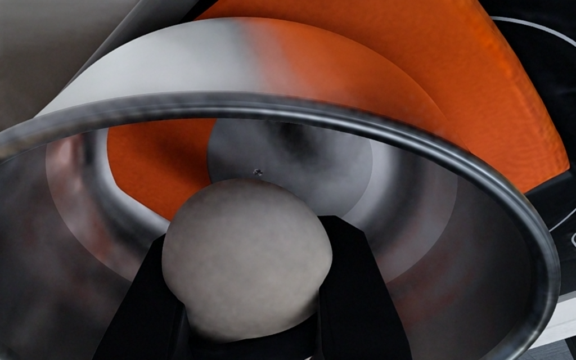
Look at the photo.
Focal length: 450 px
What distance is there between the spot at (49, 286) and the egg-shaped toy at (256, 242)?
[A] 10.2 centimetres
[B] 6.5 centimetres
[B]
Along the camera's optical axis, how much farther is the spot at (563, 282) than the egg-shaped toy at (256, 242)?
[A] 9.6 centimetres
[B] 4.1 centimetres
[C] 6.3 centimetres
[A]
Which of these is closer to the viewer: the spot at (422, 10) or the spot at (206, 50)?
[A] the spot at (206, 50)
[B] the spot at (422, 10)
[A]
